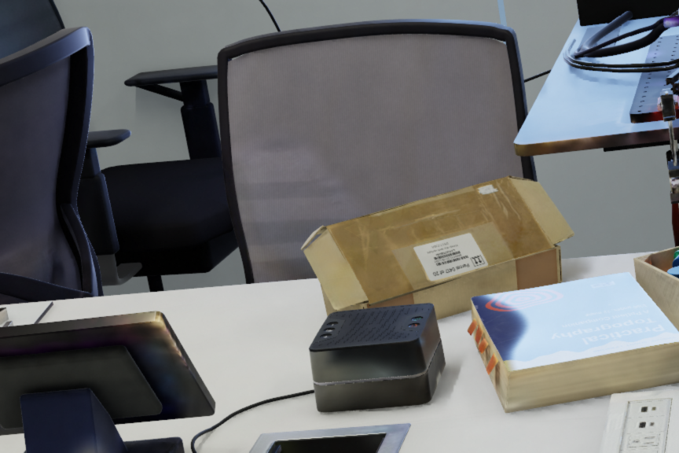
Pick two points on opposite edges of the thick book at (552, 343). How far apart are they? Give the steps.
Real size ≈ 20.8 cm
Edges: (480, 356), (671, 322)
Apparent size = √((671 − 480)² + (356 − 322)²) = 194 px
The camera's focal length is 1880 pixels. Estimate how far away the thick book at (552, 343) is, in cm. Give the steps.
Distance = focal length × real size / apparent size = 1880 × 20.8 / 194 = 201.6 cm
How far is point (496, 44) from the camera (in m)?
2.543
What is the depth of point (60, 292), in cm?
302.8
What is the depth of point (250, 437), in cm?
191.8
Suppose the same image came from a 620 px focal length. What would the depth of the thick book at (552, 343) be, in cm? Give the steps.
Distance = focal length × real size / apparent size = 620 × 20.8 / 194 = 66.5 cm
